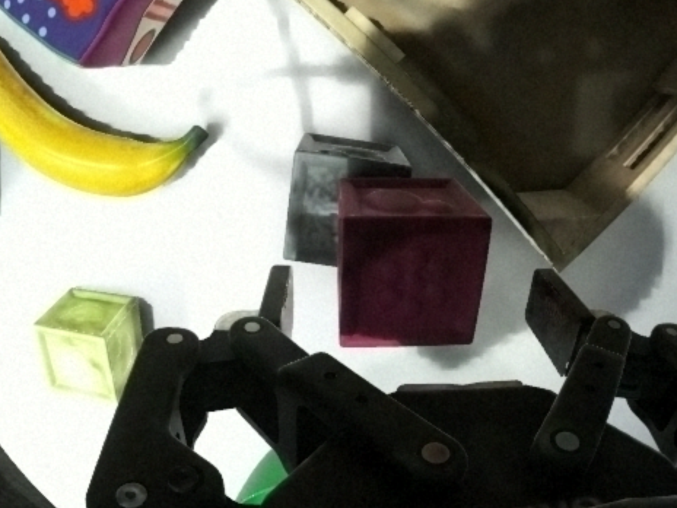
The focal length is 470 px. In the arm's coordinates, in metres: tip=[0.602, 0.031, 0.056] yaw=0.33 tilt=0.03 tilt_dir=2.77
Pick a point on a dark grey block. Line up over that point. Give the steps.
Dark grey block: at (304, 243)
Going straight down, the gripper lands at: (396, 229)
Offset right in the picture ≈ -0.042 m
Offset up in the picture ≈ -0.010 m
Picture right, in the arm's axes = (cos(yaw), sin(yaw)) = (cos(0.33), sin(0.33)) = (0.946, 0.324)
Picture up, in the arm's axes = (-sin(yaw), cos(yaw)) = (-0.324, 0.946)
Move = offset right × picture right + offset up × picture up = -0.042 × (0.946, 0.324) + (-0.010) × (-0.324, 0.946) = (-0.036, -0.023) m
New position = tip + move = (0.602, 0.031) + (-0.036, -0.023) = (0.566, 0.008) m
Distance to move = √((-0.036)² + (-0.023)²) = 0.043 m
Lined up to begin with (within 0.02 m)? 0.043 ≥ 0.02, so no
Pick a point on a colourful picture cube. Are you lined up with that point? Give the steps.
Colourful picture cube: at (86, 6)
Going straight down, the gripper lands at: (396, 229)
Offset right in the picture ≈ -0.133 m
Offset up in the picture ≈ 0.103 m
Picture right, in the arm's axes = (cos(yaw), sin(yaw)) = (cos(0.33), sin(0.33)) = (0.946, 0.324)
Picture up, in the arm's axes = (-sin(yaw), cos(yaw)) = (-0.324, 0.946)
Move = offset right × picture right + offset up × picture up = -0.133 × (0.946, 0.324) + 0.103 × (-0.324, 0.946) = (-0.159, 0.054) m
New position = tip + move = (0.602, 0.031) + (-0.159, 0.054) = (0.443, 0.085) m
Distance to move = √((-0.159)² + 0.054²) = 0.168 m
Lined up (within 0.02 m)? 0.168 ≥ 0.02, so no
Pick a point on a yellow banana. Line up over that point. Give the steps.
Yellow banana: at (94, 174)
Going straight down, the gripper lands at: (396, 229)
Offset right in the picture ≈ -0.159 m
Offset up in the picture ≈ 0.018 m
Picture right, in the arm's axes = (cos(yaw), sin(yaw)) = (cos(0.33), sin(0.33)) = (0.946, 0.324)
Picture up, in the arm's axes = (-sin(yaw), cos(yaw)) = (-0.324, 0.946)
Move = offset right × picture right + offset up × picture up = -0.159 × (0.946, 0.324) + 0.018 × (-0.324, 0.946) = (-0.156, -0.034) m
New position = tip + move = (0.602, 0.031) + (-0.156, -0.034) = (0.446, -0.003) m
Distance to move = √((-0.156)² + (-0.034)²) = 0.160 m
Lined up to begin with (within 0.02 m)? 0.160 ≥ 0.02, so no
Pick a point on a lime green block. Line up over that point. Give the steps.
Lime green block: at (83, 329)
Going straight down, the gripper lands at: (396, 229)
Offset right in the picture ≈ -0.178 m
Offset up in the picture ≈ -0.076 m
Picture right, in the arm's axes = (cos(yaw), sin(yaw)) = (cos(0.33), sin(0.33)) = (0.946, 0.324)
Picture up, in the arm's axes = (-sin(yaw), cos(yaw)) = (-0.324, 0.946)
Move = offset right × picture right + offset up × picture up = -0.178 × (0.946, 0.324) + (-0.076) × (-0.324, 0.946) = (-0.144, -0.130) m
New position = tip + move = (0.602, 0.031) + (-0.144, -0.130) = (0.458, -0.099) m
Distance to move = √((-0.144)² + (-0.130)²) = 0.194 m
Lined up to begin with (within 0.02 m)? 0.194 ≥ 0.02, so no
